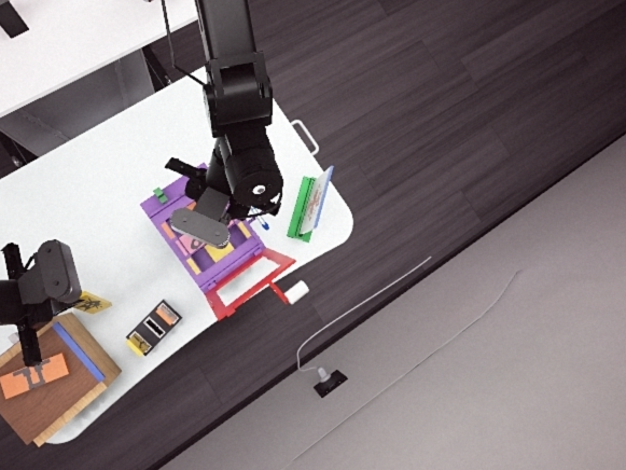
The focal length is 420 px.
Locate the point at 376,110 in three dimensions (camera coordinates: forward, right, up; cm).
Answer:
(167.2, 24.9, 49.8)

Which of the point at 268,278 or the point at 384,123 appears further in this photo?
the point at 384,123

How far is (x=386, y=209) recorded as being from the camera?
5.386 ft

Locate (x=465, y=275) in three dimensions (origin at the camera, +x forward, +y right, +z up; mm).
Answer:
(1383, 480, -124)

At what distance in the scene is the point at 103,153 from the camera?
79.2 cm

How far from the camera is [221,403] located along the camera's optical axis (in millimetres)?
1432

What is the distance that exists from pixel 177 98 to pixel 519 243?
3.664 feet

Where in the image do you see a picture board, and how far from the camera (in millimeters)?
[313,223], 753 millimeters

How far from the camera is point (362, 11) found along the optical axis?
5.577ft

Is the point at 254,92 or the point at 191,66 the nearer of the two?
the point at 254,92

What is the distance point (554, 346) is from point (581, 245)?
44.1cm

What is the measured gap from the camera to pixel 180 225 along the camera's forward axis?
1.702 feet

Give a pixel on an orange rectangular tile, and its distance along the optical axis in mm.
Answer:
(50, 370), 626 mm

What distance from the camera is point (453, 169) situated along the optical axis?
5.667 feet

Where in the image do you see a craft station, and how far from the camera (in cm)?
(199,264), 72.6 cm

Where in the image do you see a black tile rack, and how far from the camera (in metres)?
(153, 330), 0.758 metres

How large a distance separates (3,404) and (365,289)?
3.871 ft

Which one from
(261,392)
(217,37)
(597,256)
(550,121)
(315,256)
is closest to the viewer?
(217,37)

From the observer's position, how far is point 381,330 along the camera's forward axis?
4.431 feet

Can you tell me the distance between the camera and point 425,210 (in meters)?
1.680

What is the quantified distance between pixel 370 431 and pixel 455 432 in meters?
0.196
